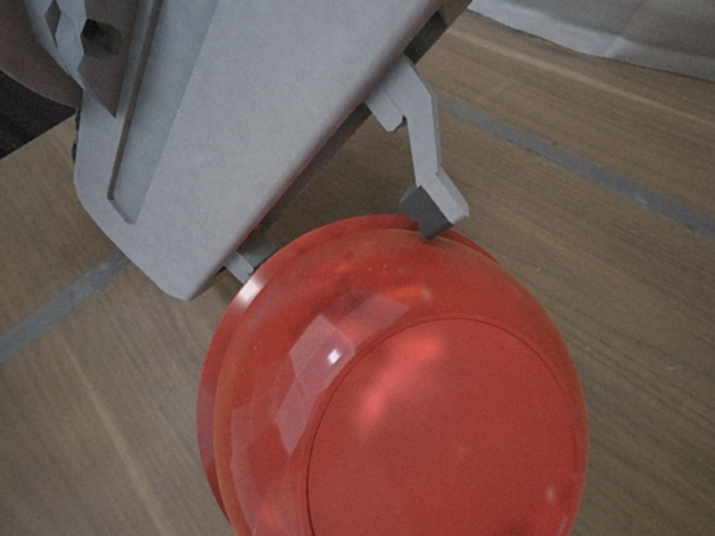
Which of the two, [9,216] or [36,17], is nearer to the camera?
[36,17]

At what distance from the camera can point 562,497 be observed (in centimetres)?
7.8

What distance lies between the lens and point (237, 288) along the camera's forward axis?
0.627 ft

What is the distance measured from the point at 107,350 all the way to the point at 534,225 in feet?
1.026

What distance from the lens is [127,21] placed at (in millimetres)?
72

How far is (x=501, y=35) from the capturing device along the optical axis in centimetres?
27.5

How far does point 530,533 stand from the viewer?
75mm

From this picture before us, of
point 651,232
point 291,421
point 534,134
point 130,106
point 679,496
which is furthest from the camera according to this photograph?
point 534,134

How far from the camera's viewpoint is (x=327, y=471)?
6.6cm

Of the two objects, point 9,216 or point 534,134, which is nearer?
point 534,134

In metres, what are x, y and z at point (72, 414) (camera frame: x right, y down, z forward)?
(-0.182, 0.094, 0.168)

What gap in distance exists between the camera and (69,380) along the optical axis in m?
0.177

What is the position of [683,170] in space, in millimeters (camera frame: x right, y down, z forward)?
(241, -72, 195)

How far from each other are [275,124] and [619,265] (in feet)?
0.725

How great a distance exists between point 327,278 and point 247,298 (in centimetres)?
4.8

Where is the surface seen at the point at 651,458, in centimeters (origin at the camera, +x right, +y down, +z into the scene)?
(14.9, 9.6, 13.3)

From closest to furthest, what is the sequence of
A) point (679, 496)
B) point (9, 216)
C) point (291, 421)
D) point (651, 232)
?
point (291, 421), point (679, 496), point (651, 232), point (9, 216)

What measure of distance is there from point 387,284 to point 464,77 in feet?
0.907

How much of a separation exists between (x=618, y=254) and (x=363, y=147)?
0.202 meters

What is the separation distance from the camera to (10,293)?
208 millimetres

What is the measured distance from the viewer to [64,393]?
0.174m

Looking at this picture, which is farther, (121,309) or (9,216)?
(9,216)

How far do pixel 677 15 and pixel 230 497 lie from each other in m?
0.408
